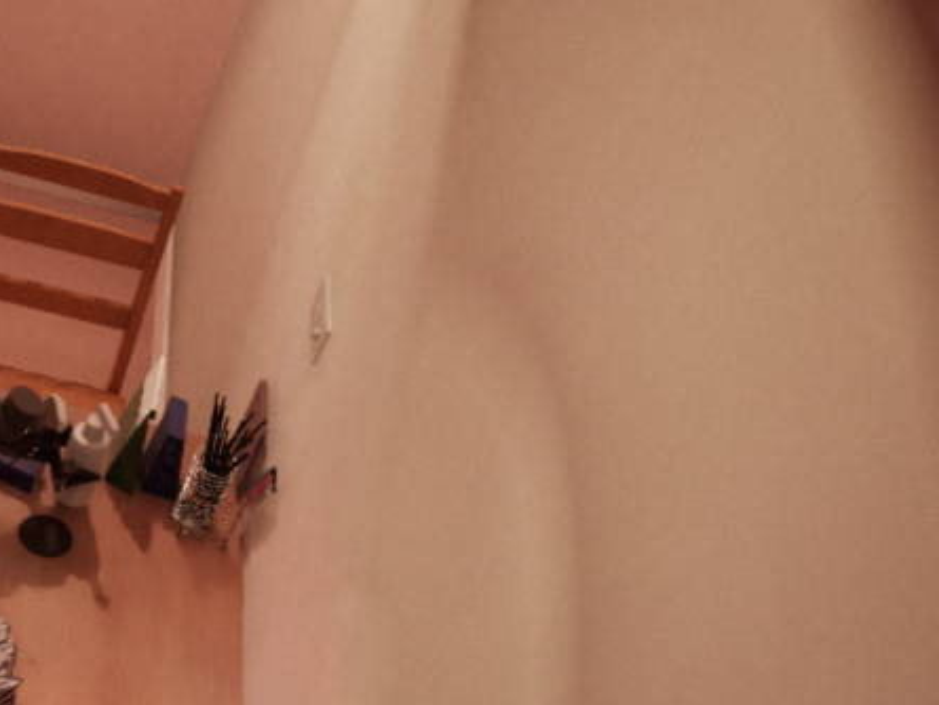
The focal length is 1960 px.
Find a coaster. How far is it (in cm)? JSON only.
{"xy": [41, 535], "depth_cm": 330.7}
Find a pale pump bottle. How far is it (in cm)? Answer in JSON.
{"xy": [81, 448], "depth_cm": 323.9}
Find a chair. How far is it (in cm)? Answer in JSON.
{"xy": [36, 165], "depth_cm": 371.8}
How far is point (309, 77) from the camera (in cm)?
378.7
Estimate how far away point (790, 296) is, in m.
1.68
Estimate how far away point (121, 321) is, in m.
3.96
